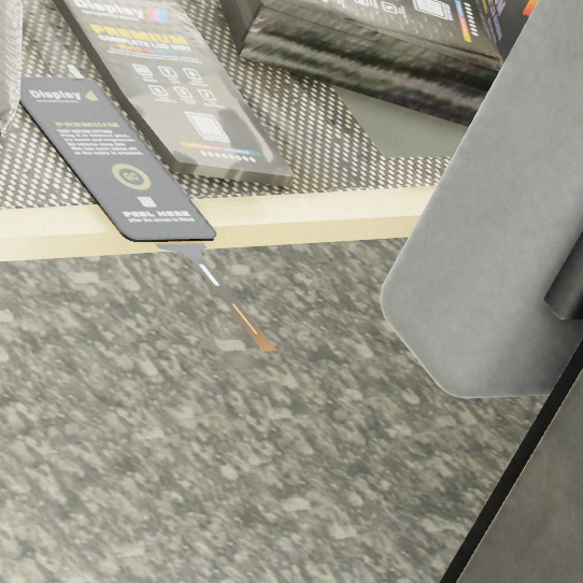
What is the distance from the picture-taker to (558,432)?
2.01 meters

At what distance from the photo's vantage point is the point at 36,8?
2.41m

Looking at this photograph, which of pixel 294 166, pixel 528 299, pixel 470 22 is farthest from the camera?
pixel 470 22

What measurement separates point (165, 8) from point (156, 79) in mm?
98

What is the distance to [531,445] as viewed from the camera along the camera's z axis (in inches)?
80.19

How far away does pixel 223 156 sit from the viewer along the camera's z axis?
7.677 feet

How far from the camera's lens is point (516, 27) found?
2.56m

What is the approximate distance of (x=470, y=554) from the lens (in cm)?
207.5

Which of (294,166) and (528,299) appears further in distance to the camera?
(294,166)

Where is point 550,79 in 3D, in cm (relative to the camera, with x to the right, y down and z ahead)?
(13.4, -11.0, 196.2)

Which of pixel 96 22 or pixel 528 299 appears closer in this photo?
pixel 528 299

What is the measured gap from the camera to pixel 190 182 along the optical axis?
91.33 inches

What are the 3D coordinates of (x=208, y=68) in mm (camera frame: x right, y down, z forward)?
(-54, -143, 2425)

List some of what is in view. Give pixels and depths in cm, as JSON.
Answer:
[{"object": "dark grey packet", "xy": [148, 88], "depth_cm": 236.8}]

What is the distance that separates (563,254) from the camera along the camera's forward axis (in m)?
1.99

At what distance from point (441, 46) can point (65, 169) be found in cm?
34.0

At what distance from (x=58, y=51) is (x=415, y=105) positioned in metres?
0.27

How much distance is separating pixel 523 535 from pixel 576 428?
0.234 feet
